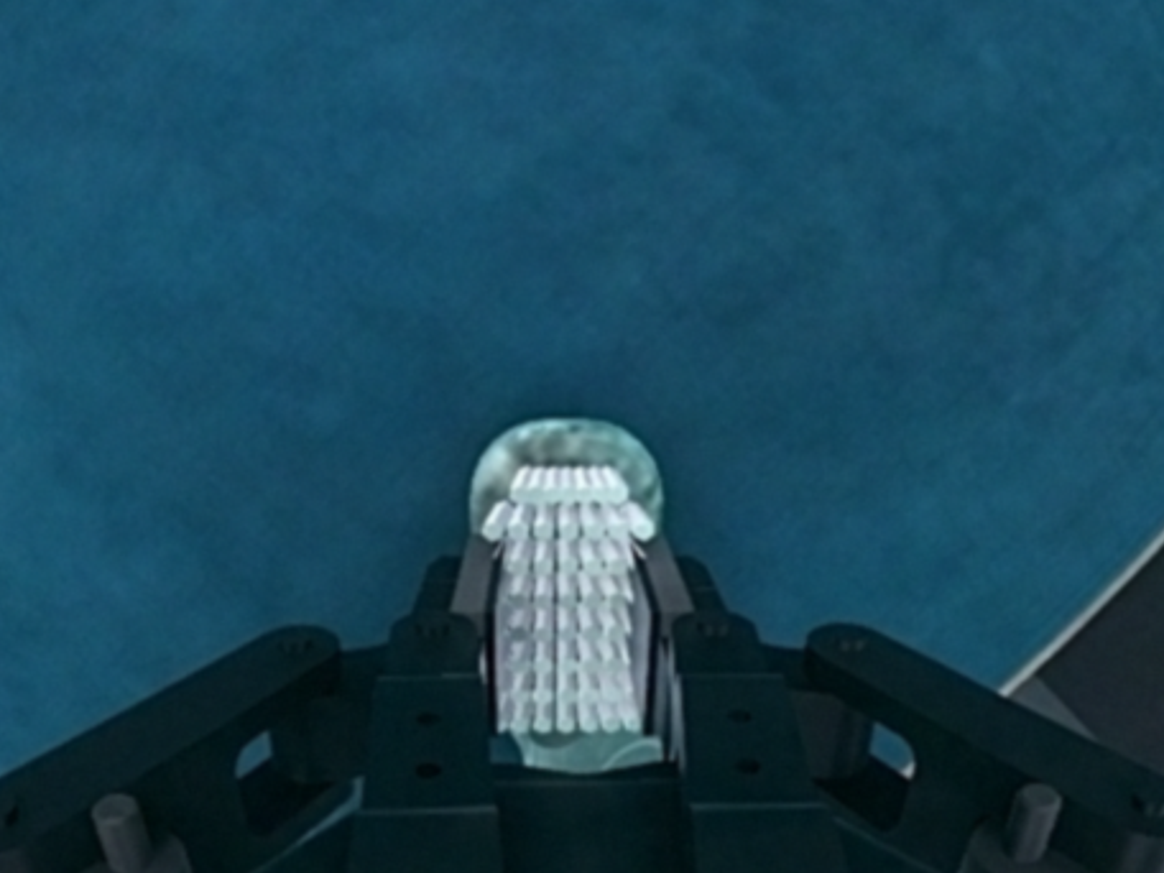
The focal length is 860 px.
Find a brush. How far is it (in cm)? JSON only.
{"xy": [565, 514], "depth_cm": 14.4}
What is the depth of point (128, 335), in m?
0.175
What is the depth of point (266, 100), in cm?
16.4
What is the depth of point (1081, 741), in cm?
8.0
